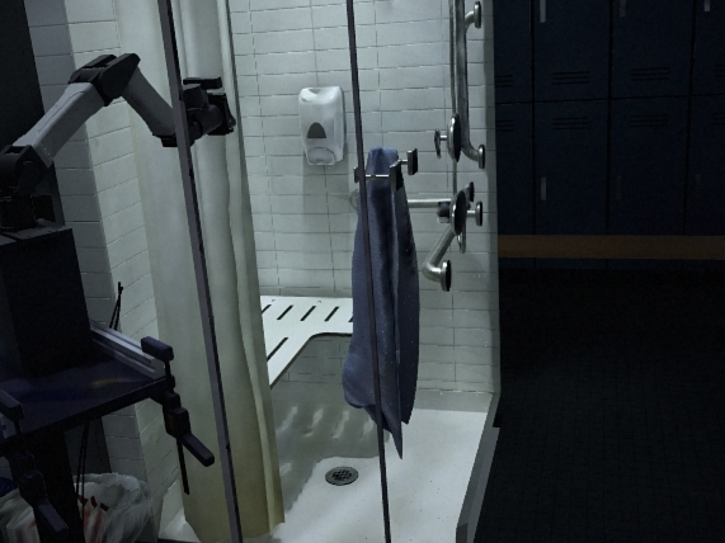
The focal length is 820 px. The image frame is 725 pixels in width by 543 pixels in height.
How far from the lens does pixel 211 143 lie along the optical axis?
2126 mm

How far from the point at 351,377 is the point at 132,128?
0.925m

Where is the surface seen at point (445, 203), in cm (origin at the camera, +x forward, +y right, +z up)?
(232.5, 23.2, 19.1)

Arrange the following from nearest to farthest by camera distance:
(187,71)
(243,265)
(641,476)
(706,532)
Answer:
(187,71) < (243,265) < (706,532) < (641,476)

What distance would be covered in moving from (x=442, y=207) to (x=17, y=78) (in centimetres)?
119.8

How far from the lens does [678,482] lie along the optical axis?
268.9 cm

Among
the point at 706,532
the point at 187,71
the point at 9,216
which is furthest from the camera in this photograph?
the point at 706,532

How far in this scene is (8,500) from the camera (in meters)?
2.410

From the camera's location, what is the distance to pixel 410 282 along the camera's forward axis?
6.287 feet

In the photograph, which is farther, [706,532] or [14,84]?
[706,532]

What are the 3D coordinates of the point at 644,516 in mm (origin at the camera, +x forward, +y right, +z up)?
(2528, 861, -751)

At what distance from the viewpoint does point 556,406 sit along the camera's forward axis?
127.62 inches

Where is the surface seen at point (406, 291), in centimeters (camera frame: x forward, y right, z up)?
(192.2, 10.4, -4.6)

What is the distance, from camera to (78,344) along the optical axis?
1.579m

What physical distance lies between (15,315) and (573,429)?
2.174m

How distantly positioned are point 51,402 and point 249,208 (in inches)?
37.02

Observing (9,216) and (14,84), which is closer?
(9,216)

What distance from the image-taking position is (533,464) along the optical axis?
2851mm

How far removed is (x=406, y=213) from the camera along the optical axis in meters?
1.844

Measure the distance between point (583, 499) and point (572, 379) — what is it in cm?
87.8

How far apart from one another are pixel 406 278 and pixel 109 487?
1.105 meters

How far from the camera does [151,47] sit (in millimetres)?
2066

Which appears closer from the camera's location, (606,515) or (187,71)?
(187,71)
